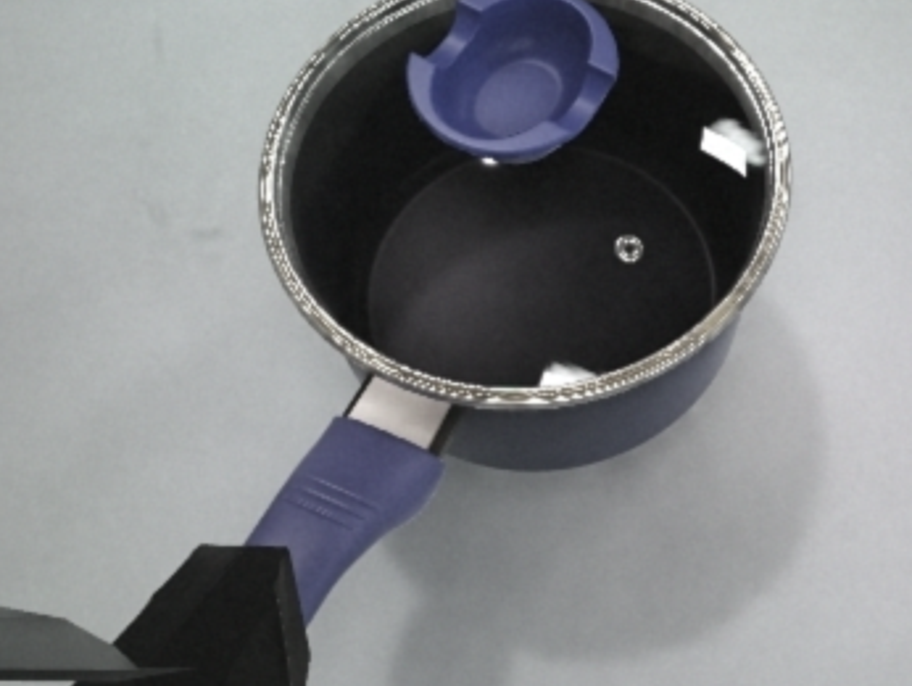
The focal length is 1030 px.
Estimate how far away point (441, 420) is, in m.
0.30
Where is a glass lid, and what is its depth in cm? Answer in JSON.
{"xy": [507, 172], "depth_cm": 30.3}
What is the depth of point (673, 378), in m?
0.33
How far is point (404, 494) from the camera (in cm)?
28.8
